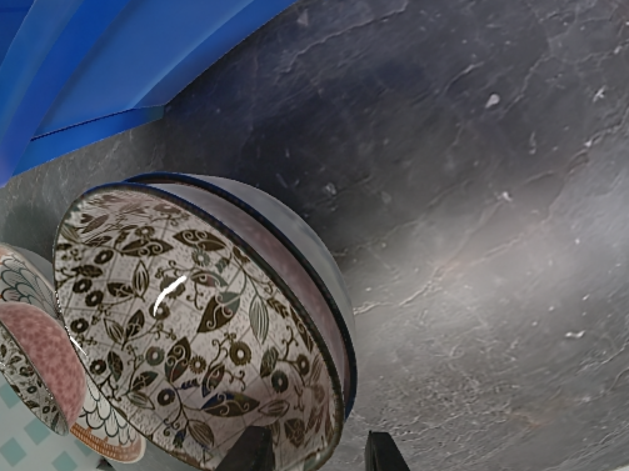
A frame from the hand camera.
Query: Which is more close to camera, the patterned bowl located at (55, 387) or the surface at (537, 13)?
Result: The surface at (537, 13).
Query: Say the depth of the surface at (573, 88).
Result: It's about 10.6 cm away.
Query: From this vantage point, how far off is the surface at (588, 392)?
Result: Close to 14.2 cm.
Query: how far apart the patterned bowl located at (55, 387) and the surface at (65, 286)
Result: Estimated: 13.9 cm.
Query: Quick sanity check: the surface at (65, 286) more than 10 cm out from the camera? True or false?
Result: true
